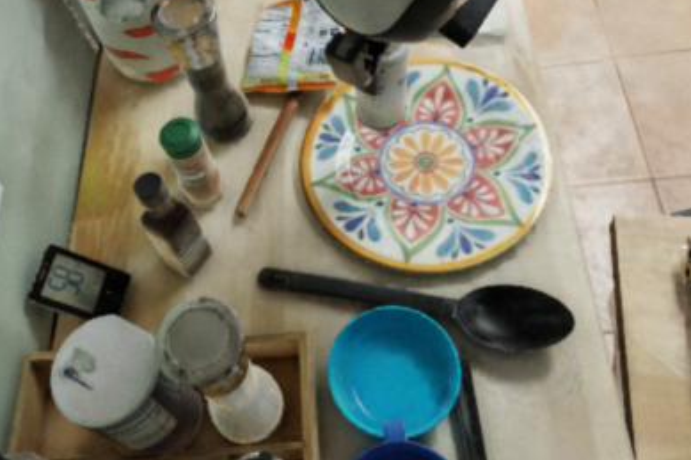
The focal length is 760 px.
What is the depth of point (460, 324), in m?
0.706
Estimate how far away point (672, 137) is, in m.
1.844
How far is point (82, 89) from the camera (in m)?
0.915
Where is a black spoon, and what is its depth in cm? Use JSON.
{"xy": [480, 311], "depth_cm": 72.2}
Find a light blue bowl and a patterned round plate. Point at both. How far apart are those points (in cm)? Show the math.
Light blue bowl: at (381, 345), depth ~ 71.6 cm
Patterned round plate: at (469, 214), depth ~ 77.7 cm
Difference across the image ~ 15.2 cm
Depth difference = 77.7 - 71.6 = 6.1 cm
Straight-line distance = sqrt(difference across the image**2 + depth difference**2) = sqrt(15.2**2 + 6.1**2) = 16.4 cm
